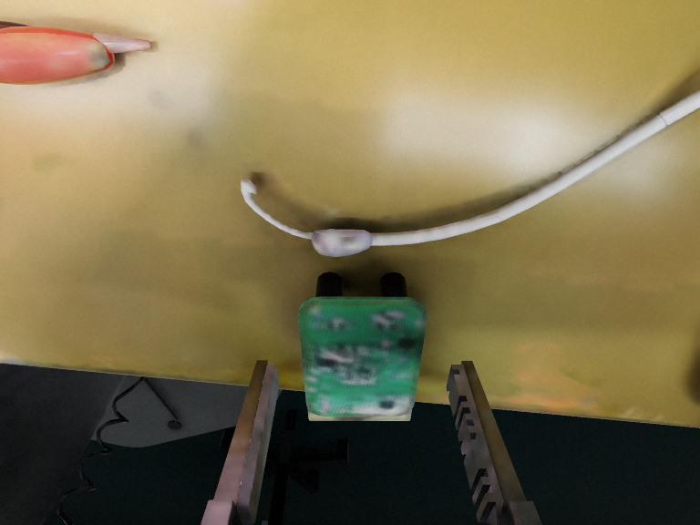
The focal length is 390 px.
Operator: Say whether the surface at x=527, y=200 is located less than 78 mm from the camera that shot this. Yes or no?
Robot: No
Operator: How much distance separates the camera from the white cable at x=322, y=242 in millimetres? Just the number.
Robot: 122
Operator: In terms of distance to the camera, which is greater: the green circuit board at x=376, y=342 or the surface at x=571, y=456?
Robot: surface at x=571, y=456
Operator: So is the surface at x=617, y=49 further from the camera than 60 mm, would you say? Yes or no?
Robot: Yes
